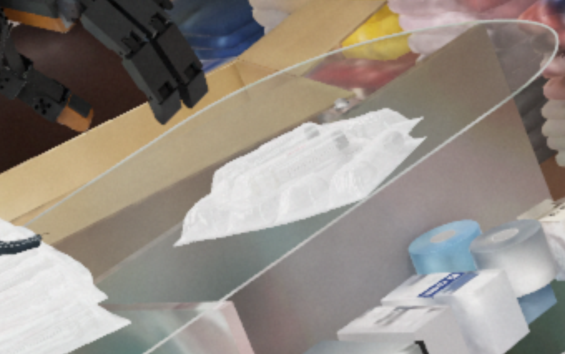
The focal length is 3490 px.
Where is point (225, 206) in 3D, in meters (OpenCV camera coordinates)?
(-0.052, 0.027, 3.174)

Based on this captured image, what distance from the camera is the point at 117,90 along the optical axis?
15.131 feet

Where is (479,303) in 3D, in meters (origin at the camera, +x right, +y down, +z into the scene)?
(0.186, 0.120, 3.312)

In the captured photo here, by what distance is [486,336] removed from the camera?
3.326 m

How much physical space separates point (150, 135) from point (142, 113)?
31mm

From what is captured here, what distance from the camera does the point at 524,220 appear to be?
3405mm

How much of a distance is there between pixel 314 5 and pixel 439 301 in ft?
3.970

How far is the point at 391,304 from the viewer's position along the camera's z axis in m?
3.385

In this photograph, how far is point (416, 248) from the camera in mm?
3440

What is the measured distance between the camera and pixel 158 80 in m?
3.067

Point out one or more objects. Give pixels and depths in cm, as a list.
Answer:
- pale grey tape roll (519, 260): 335.2 cm

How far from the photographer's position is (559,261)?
3449 mm

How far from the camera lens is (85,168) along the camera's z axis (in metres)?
4.510
